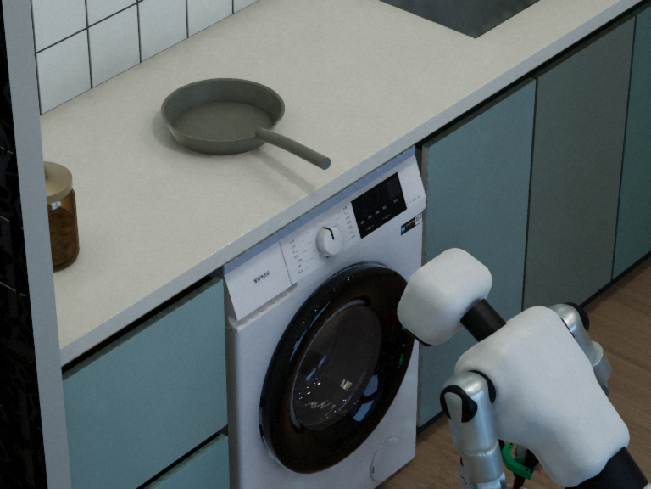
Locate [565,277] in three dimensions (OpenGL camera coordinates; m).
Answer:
(0.591, -0.080, -5.258)

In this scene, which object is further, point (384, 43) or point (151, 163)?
point (384, 43)

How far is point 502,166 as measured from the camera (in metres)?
4.82

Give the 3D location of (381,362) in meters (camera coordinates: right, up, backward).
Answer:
(0.121, -0.258, -4.671)

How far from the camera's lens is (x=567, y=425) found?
4120 mm

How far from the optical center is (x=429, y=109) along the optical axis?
4501mm

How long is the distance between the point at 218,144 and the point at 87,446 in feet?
2.28

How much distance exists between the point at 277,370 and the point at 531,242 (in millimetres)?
955

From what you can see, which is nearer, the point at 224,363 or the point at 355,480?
the point at 224,363

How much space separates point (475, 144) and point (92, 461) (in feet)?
3.90

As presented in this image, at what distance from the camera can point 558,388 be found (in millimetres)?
4145

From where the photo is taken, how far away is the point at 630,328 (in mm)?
5427

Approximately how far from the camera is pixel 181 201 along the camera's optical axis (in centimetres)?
420.8

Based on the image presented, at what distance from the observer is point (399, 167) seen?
4.52m

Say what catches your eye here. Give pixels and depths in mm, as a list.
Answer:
- washing machine drawer (258,277): 4240 mm
- pan (197,127): 4433 mm
- washing machine knob (333,238): 4352 mm
- cabinet door (563,169): 5041 mm
- washing machine filter cover (381,470): 4877 mm

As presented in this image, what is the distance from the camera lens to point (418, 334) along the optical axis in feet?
13.94

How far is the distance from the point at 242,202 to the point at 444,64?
0.70 metres

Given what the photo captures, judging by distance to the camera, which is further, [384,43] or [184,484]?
[384,43]
